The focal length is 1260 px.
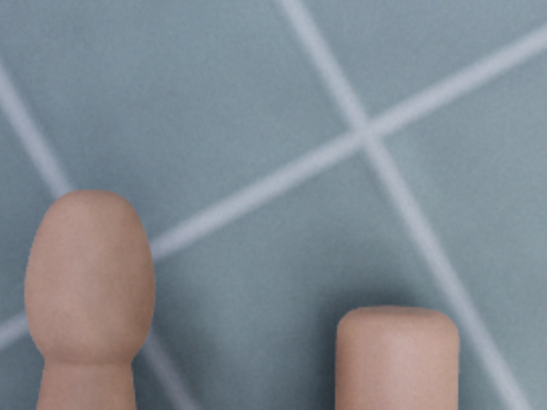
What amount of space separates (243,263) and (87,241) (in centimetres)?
4.4

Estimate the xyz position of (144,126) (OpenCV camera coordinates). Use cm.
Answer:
(-1.7, -1.0, 16.6)

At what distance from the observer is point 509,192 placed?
0.172m

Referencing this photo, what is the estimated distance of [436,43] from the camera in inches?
6.71

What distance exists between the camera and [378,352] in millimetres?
153

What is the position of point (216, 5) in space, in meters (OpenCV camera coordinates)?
(-0.008, -0.026, 0.167)

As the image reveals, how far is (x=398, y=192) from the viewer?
17.0 cm

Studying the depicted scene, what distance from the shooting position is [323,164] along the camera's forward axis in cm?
16.9

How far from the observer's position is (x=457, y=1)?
171 mm

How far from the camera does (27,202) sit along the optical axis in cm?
16.5

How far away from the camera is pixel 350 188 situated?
0.555 feet

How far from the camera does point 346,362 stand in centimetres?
15.7

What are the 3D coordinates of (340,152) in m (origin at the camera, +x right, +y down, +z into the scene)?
(0.009, -0.007, 0.169)
